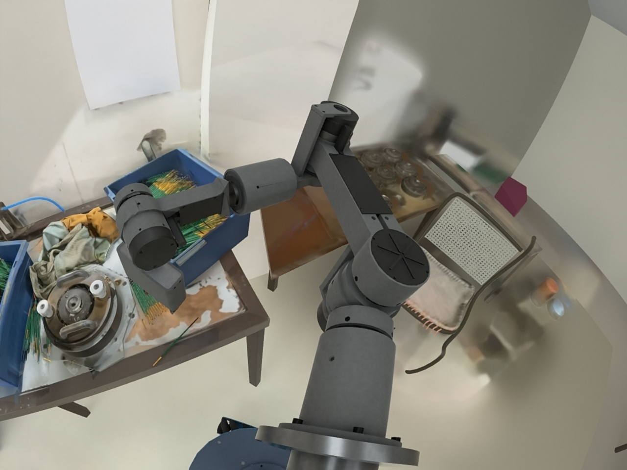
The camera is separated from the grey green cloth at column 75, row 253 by sixty-two centimetres.
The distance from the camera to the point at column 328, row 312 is thirty-eight centimetres.
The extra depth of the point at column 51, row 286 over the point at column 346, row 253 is fifteen centimetres.
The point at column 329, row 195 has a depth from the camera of forty centimetres.
